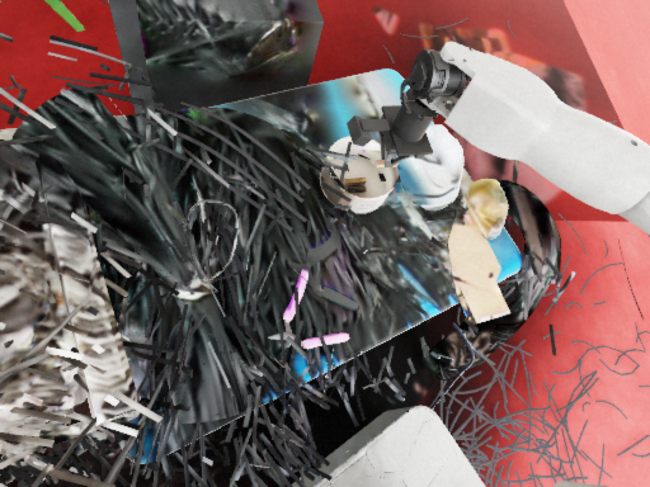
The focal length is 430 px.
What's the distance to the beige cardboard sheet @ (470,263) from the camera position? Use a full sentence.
In camera coordinates, the beige cardboard sheet @ (470,263) has a depth of 896 mm.
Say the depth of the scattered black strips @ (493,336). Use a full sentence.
In this image, the depth of the scattered black strips @ (493,336) is roughly 1089 mm.
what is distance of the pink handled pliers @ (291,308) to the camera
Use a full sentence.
In this image, the depth of the pink handled pliers @ (291,308) is roughly 731 mm.
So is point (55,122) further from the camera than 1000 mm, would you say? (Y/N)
N
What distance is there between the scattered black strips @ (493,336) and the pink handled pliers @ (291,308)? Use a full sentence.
Measured point to point, the scattered black strips @ (493,336) and the pink handled pliers @ (291,308) are 619 mm apart.
